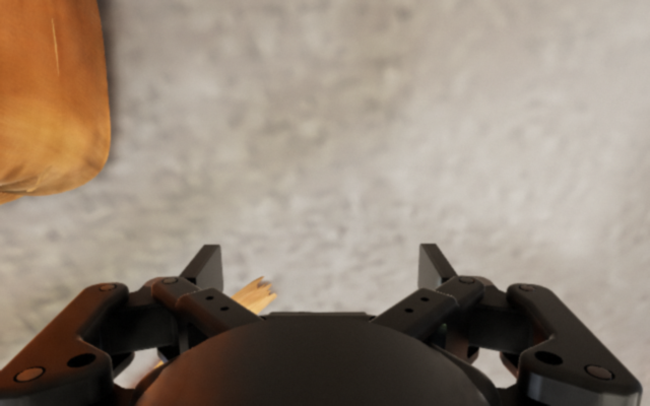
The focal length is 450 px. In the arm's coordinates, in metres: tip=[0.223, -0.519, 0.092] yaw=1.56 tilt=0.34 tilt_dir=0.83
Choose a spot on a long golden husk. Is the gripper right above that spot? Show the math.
Long golden husk: pixel (250, 298)
Spot straight below the gripper: (278, 165)
Gap right in the picture ≈ -0.027 m
Gap up in the picture ≈ -0.107 m
Picture right, in the arm's axes = (cos(yaw), sin(yaw)) = (cos(1.56), sin(1.56)) = (0.011, 1.000)
Picture up, in the arm's axes = (-sin(yaw), cos(yaw)) = (-1.000, 0.011)
Move = gap right × picture right + gap up × picture up = -0.027 × (0.011, 1.000) + (-0.107) × (-1.000, 0.011) = (0.107, -0.028) m
New position = tip + move = (0.223, -0.519) + (0.107, -0.028) = (0.330, -0.547) m
Distance to move = √(0.107² + (-0.028)²) = 0.111 m
Lined up (within 0.02 m)? 0.111 ≥ 0.02, so no
